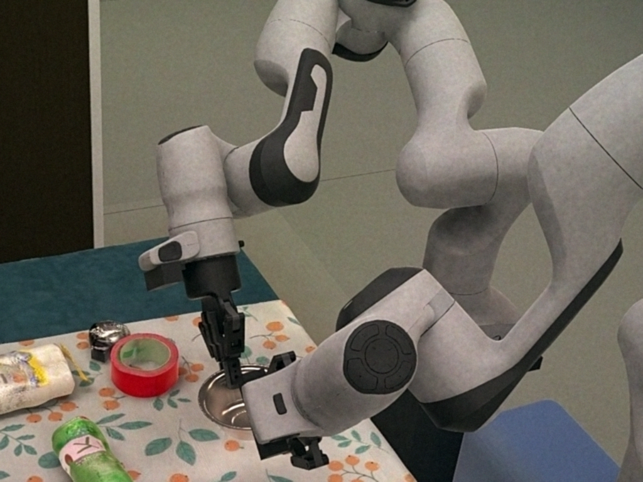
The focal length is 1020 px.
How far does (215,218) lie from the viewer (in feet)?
4.354

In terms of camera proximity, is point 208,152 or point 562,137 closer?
point 562,137

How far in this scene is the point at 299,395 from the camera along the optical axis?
102.8cm

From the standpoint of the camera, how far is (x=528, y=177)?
0.973 meters

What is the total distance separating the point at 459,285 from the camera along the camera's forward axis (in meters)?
1.561

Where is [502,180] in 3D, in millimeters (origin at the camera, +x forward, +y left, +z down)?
(1470, -260, -87)

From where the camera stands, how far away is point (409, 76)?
1567 millimetres

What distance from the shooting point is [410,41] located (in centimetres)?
156.2

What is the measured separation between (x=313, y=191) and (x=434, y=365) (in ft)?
1.410

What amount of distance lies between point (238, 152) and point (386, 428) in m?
0.635

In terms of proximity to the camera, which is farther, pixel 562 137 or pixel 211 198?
pixel 211 198

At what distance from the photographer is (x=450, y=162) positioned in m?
1.438

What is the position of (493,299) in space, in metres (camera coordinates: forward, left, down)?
(1.627, -0.274, 0.094)

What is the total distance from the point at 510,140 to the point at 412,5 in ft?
0.876

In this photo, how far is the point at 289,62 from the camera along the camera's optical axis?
144.6 centimetres

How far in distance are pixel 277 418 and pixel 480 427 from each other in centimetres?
20.3

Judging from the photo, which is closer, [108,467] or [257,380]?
[257,380]

